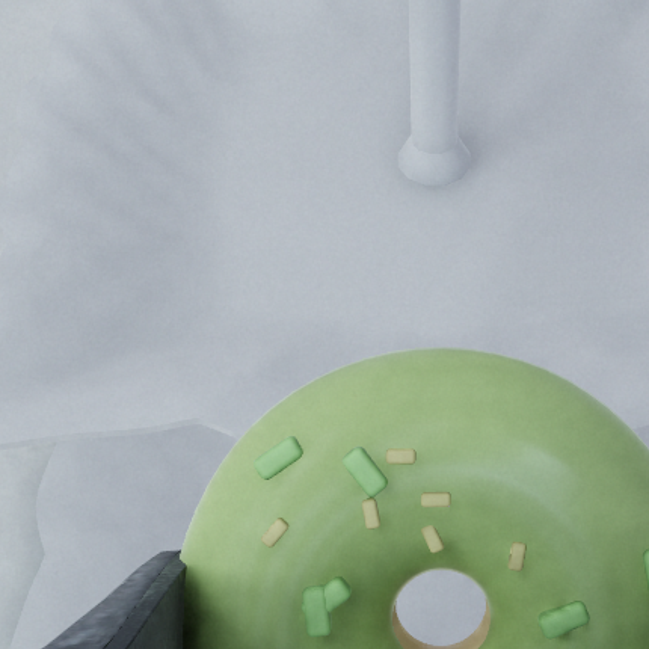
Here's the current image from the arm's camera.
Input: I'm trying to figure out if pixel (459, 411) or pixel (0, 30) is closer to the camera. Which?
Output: pixel (459, 411)
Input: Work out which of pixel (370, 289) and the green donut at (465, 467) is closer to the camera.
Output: the green donut at (465, 467)
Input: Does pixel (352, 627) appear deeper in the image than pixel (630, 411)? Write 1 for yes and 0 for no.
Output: 0
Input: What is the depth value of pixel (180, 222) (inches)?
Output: approx. 10.4 inches
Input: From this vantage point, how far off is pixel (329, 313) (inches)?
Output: approx. 9.7 inches
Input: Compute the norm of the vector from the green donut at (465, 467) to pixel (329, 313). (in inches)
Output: approx. 4.9 inches
